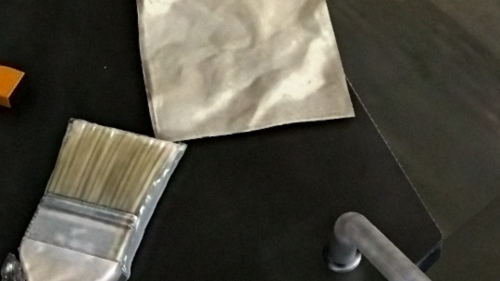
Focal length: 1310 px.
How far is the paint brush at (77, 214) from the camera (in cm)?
65.5
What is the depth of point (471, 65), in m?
1.63
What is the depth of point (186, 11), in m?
0.74
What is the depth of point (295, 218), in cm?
64.8
